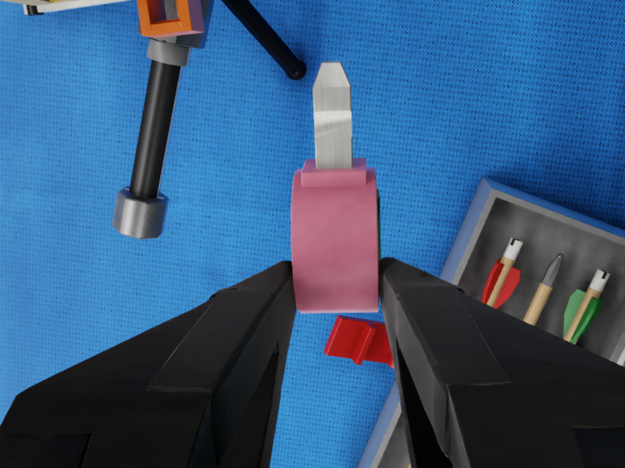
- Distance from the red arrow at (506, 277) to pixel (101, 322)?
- 27.2 cm
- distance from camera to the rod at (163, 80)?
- 37.5 cm
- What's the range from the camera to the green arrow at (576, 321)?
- 43.9 cm
